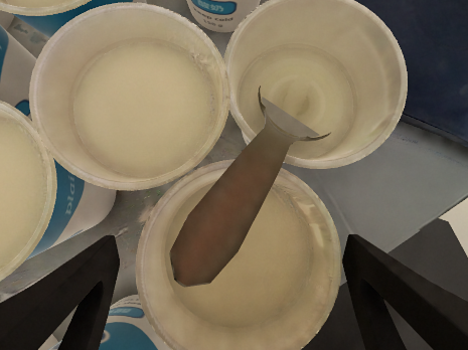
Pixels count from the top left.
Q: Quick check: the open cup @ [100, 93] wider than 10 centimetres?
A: nope
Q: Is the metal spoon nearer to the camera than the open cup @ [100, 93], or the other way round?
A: metal spoon
